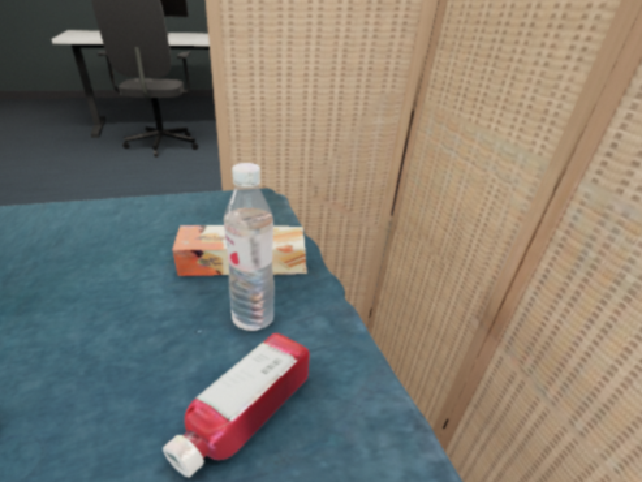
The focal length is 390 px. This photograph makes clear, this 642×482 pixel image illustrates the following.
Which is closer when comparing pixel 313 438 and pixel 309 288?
pixel 313 438

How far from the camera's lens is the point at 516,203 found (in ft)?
2.54

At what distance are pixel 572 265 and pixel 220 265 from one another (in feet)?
1.90

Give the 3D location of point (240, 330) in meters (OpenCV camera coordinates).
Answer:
(-0.125, 0.144, 0.560)

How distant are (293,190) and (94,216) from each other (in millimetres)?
519

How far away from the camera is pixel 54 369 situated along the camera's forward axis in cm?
46.7

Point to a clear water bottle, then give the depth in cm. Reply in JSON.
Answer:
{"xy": [257, 263], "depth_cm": 50.9}

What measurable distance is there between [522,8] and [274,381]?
0.74 metres

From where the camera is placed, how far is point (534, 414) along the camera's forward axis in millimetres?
705

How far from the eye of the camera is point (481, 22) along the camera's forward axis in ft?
2.85

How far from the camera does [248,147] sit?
110.1 cm

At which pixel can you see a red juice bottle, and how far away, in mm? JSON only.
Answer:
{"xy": [275, 369], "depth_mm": 420}

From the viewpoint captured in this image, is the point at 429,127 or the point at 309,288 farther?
the point at 429,127

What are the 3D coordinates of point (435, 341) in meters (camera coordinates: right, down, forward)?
(0.300, 0.293, 1.027)

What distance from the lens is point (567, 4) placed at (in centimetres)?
69.4

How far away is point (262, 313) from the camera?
1.797 feet

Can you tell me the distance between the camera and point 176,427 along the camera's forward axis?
0.40 m

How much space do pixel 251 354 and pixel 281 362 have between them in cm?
3.8

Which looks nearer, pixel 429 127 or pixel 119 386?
pixel 119 386
